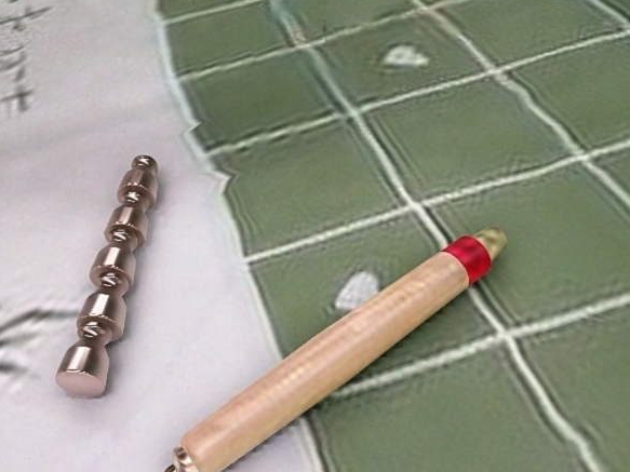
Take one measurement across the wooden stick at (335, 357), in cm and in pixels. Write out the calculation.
Real span ~ 1.2 cm
Endpoints: (318, 333), (350, 378)
Span in pixels = sqrt((350 - 318)**2 + (378 - 333)**2) = 55 px
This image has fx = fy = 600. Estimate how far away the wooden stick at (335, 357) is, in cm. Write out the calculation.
Depth = focal length * real span / span in pixels = 600 * 1.2 / 55 = 13.1 cm
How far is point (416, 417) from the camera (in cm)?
12.9
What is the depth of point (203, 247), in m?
0.17
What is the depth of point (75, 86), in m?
0.24
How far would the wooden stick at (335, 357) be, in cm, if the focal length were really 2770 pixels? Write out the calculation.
Depth = focal length * real span / span in pixels = 2770 * 1.2 / 55 = 60.4 cm
